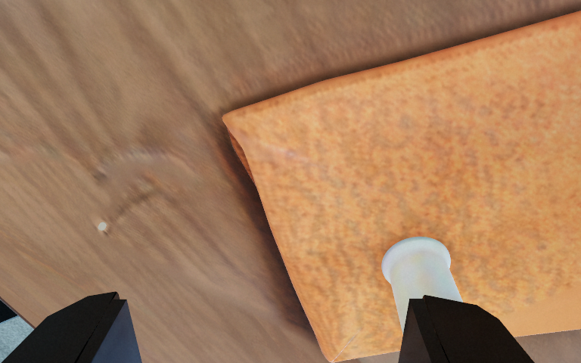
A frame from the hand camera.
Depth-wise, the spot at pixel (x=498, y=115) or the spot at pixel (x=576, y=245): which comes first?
The spot at pixel (x=498, y=115).
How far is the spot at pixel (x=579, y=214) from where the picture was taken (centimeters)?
About 19.4 cm.
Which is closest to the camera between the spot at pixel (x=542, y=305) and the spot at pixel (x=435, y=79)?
The spot at pixel (x=435, y=79).
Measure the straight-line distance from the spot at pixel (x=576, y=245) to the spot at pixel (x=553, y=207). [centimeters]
About 2.5 cm.
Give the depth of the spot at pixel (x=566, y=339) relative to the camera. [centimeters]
About 24.5 cm.
